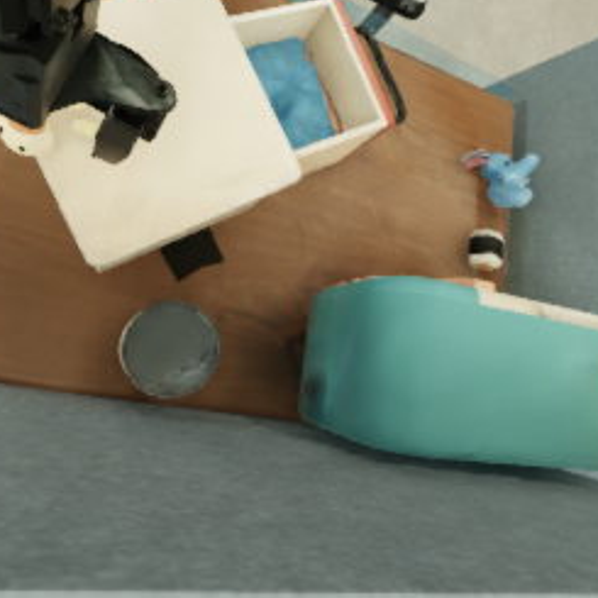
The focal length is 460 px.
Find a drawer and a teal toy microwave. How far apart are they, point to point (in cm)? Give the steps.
Drawer: pixel (342, 57), depth ≈ 37.7 cm
Teal toy microwave: pixel (457, 362), depth ≈ 27.9 cm
Difference in the image plane ≈ 23.3 cm
Depth difference = 37.7 - 27.9 = 9.8 cm
Straight-line distance = √(difference in the image plane² + depth difference²) = √(23.3² + 9.8²) = 25.3 cm
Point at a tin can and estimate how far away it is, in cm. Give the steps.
Location: (181, 333)
Edges: (134, 384), (204, 313)
Span in pixels = √((204 - 134)² + (384 - 313)²) = 100 px
True span ≈ 6.4 cm
Distance from the camera = focal length × true span / span in pixels = 460 × 6.4 / 100 = 29.4 cm
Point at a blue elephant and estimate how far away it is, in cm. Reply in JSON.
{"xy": [501, 181], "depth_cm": 48.5}
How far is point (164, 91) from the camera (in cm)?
17.7
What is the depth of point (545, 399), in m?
0.297
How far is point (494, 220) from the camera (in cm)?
51.3
